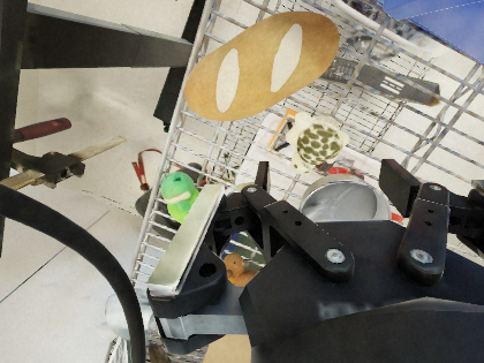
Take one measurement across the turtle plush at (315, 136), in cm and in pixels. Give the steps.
Actual size: about 6.0 cm
Opposite edges: (291, 161), (334, 118)
Apparent size = sqrt((334 - 291)^2 + (161 - 118)^2) = 61 px
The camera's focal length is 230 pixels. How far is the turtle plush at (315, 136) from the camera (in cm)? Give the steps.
Distance = focal length * actual size / apparent size = 230 * 6.0 / 61 = 22.6 cm
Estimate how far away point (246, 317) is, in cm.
6.6
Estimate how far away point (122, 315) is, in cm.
32.7
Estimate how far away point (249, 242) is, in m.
0.777
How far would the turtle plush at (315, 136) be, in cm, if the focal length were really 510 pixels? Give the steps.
Distance = focal length * actual size / apparent size = 510 * 6.0 / 61 = 50.2 cm
